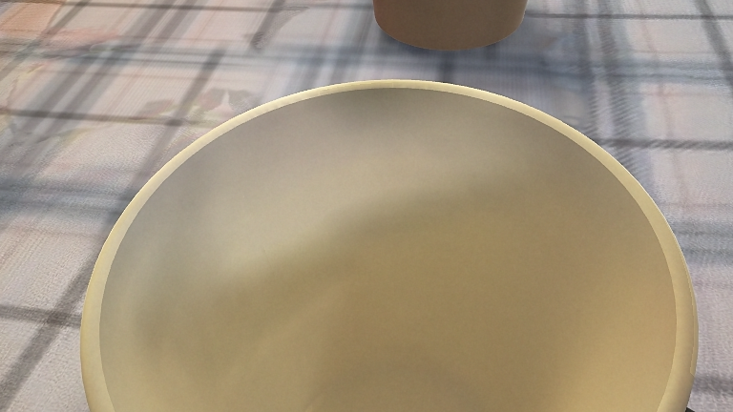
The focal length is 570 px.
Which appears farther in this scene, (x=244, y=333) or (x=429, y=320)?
(x=429, y=320)

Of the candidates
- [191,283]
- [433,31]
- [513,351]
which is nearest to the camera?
[191,283]

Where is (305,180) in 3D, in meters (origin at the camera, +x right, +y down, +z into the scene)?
(-0.011, -0.005, 0.103)

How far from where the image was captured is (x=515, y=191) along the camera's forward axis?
3.77 inches

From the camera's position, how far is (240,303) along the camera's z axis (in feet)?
0.343

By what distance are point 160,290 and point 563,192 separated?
0.203 feet

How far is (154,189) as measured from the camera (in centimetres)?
8.1

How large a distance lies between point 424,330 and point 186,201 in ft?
0.228

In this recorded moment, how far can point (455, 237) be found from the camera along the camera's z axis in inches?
4.38

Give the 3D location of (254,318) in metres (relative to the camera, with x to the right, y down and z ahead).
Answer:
(-0.022, 0.022, 0.110)

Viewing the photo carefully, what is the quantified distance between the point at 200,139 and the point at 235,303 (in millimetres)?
32

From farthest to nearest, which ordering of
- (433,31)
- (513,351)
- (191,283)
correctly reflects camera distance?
(433,31)
(513,351)
(191,283)

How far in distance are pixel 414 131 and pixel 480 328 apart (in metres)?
0.049

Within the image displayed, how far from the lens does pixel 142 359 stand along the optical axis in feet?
0.244

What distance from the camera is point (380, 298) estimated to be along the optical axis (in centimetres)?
12.9

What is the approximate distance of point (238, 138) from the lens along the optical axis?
0.091 m

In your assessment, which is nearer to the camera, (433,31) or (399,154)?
(399,154)

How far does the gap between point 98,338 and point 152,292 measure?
0.016 m

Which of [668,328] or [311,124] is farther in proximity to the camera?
[311,124]

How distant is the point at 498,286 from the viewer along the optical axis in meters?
0.111

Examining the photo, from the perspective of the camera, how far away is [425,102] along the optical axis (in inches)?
3.72

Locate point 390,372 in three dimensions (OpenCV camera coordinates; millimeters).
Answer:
(6, 42, 144)

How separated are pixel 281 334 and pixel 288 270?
0.016 m
